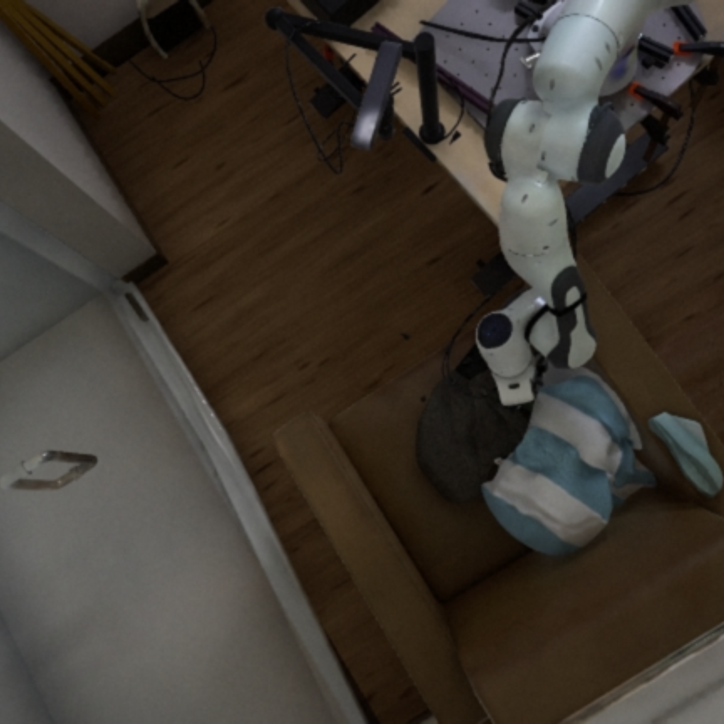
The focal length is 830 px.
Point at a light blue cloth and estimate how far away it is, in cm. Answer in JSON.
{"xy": [679, 434], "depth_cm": 160.9}
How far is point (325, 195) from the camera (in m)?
2.591
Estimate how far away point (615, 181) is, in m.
2.360
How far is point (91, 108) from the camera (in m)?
2.707
